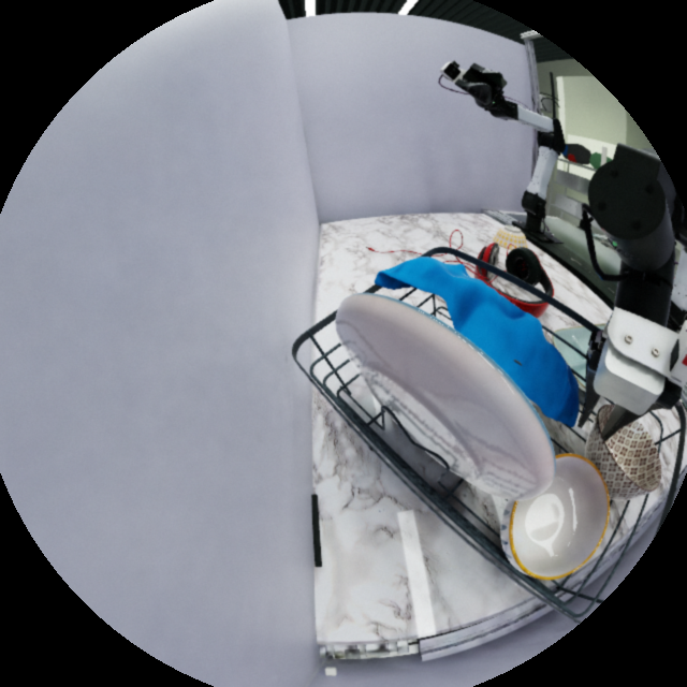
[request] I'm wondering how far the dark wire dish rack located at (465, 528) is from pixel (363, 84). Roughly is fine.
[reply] 1.17 m
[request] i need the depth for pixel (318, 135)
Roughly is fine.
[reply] 0.72 m
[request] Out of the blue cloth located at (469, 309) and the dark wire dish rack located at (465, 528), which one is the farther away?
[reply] The blue cloth
